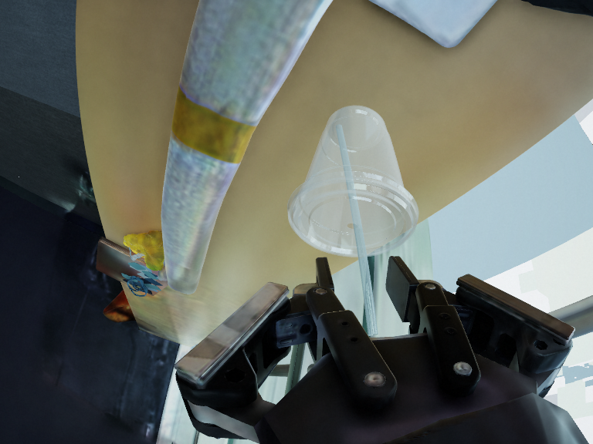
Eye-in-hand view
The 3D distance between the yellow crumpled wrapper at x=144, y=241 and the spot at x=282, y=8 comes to 21 in.
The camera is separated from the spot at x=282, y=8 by 5 in.
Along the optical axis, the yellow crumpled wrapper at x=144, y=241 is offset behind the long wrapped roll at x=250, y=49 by 15 in.
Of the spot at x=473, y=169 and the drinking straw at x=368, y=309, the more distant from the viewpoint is the spot at x=473, y=169.
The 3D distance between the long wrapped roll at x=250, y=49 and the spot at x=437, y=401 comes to 7 in.
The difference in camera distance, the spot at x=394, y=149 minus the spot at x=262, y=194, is -4 in.
